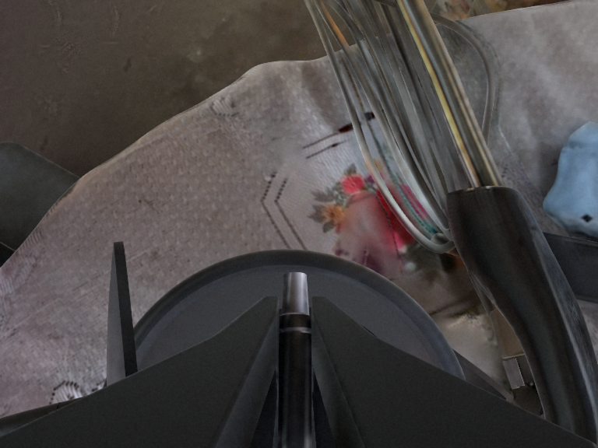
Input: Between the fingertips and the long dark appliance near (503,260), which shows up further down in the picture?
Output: The fingertips
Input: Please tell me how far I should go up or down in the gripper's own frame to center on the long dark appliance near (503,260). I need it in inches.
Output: 4.3 inches down
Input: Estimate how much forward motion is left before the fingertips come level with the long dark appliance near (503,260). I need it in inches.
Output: ~9.2 inches
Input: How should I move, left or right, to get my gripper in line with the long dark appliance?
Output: Right
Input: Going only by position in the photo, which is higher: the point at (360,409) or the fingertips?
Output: The fingertips
